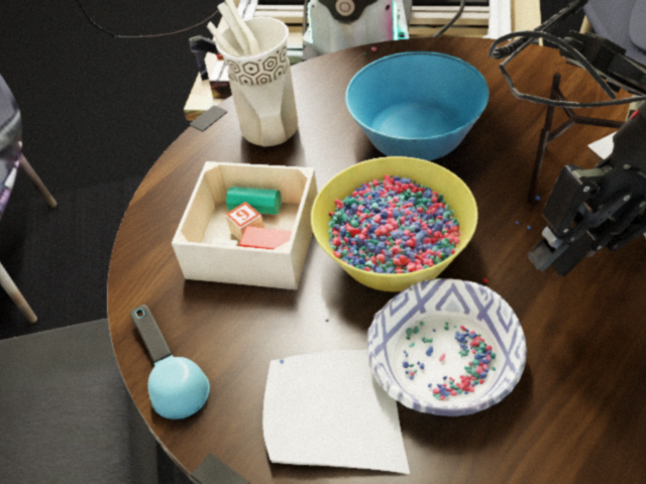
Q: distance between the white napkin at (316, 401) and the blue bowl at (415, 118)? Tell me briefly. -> About 438 millimetres apart.
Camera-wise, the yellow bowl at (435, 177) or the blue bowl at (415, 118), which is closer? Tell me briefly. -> The yellow bowl, by the look of it.
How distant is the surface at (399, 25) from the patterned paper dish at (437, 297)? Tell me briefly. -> Just about 688 millimetres.
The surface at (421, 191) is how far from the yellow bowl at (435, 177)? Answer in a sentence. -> I'd say 22 millimetres.
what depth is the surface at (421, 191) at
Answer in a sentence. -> I'd estimate 857 millimetres.
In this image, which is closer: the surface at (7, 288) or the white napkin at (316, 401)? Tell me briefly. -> The white napkin at (316, 401), I think.
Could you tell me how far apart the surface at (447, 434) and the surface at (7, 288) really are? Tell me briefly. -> Roughly 1681 millimetres in a straight line.
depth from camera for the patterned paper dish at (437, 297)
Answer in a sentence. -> I'd estimate 778 millimetres.
